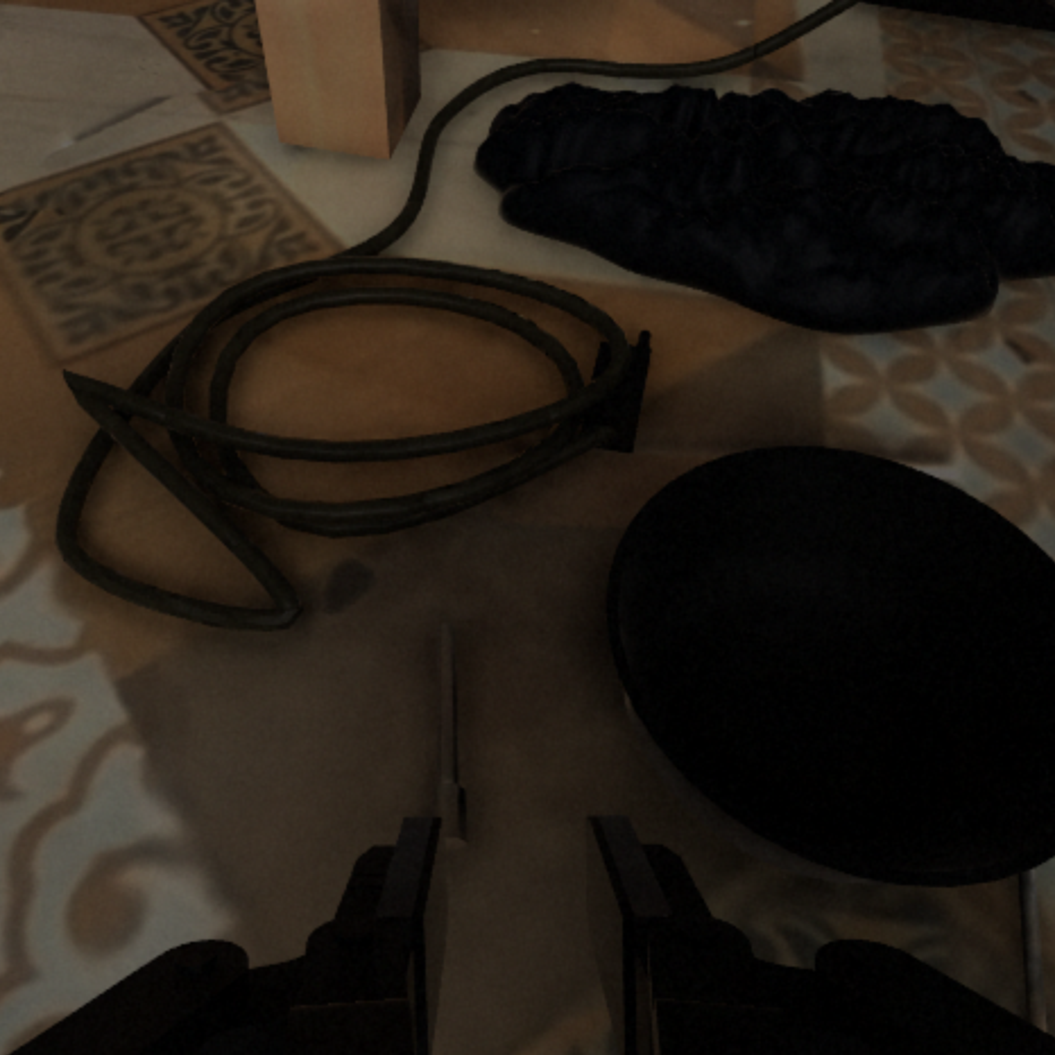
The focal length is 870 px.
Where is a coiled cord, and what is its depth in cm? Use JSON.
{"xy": [623, 367], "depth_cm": 26.3}
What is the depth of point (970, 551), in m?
0.202
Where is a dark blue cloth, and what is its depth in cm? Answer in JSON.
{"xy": [899, 241], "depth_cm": 29.4}
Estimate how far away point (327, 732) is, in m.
0.212
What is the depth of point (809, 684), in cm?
21.5
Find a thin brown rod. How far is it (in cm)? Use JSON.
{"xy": [444, 800], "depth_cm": 19.5}
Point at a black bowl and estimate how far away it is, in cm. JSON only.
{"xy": [836, 745], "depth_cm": 20.5}
